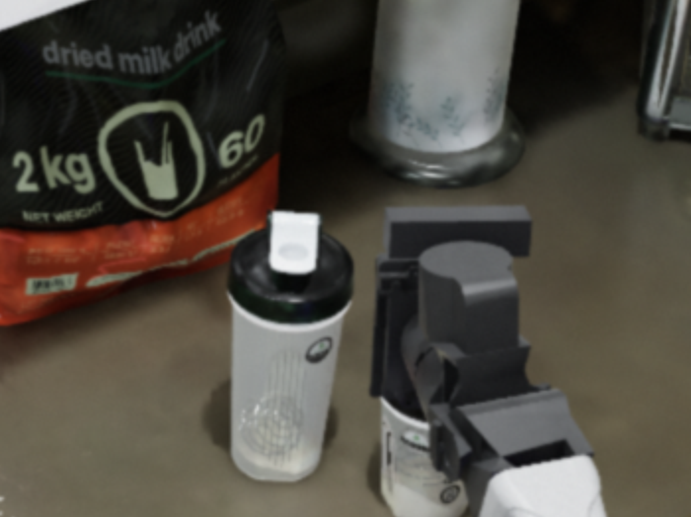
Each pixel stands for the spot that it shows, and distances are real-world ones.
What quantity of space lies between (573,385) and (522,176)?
28.6cm

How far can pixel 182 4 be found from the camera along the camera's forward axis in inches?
86.12

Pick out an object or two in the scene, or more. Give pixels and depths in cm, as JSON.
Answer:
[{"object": "bigger cup", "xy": [291, 383], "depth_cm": 206.3}, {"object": "white paper towel roll", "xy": [419, 103], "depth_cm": 241.7}, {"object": "lid", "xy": [310, 273], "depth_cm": 200.3}]

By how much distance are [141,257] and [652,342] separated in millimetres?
437

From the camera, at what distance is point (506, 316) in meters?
1.635

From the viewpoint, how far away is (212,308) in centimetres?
229.2

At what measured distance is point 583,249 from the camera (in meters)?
2.393

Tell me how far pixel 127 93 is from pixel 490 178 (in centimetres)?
42.2

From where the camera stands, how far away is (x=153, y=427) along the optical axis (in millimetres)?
2172

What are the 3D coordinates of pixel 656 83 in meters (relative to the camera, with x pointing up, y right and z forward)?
(0.159, 0.284, 2.481)

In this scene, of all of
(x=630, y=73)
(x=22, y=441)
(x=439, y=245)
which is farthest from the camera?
(x=630, y=73)

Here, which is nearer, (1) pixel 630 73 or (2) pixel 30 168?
(2) pixel 30 168

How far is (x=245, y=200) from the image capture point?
2308 mm

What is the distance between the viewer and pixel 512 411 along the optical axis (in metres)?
1.615

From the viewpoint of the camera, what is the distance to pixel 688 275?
2377 millimetres

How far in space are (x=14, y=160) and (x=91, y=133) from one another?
0.072 m

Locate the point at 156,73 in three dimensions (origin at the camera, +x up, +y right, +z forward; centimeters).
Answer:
(14.6, -14.9, 216.7)

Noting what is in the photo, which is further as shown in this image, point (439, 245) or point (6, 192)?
point (6, 192)
